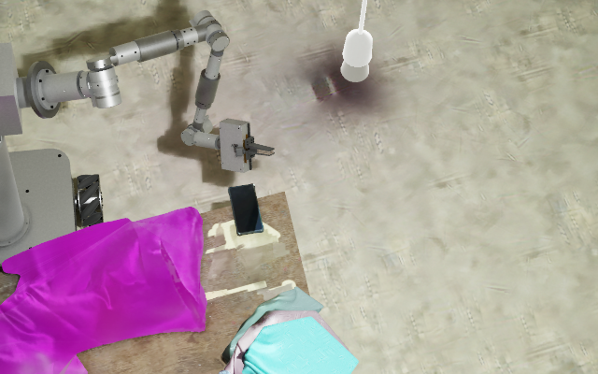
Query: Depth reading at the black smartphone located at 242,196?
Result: 4.61 m.
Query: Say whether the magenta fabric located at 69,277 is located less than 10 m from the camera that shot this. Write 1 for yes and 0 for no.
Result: 1
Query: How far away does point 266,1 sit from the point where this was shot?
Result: 5.96 m.
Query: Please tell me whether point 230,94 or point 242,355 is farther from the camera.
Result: Point 230,94.
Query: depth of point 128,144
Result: 5.62 m.
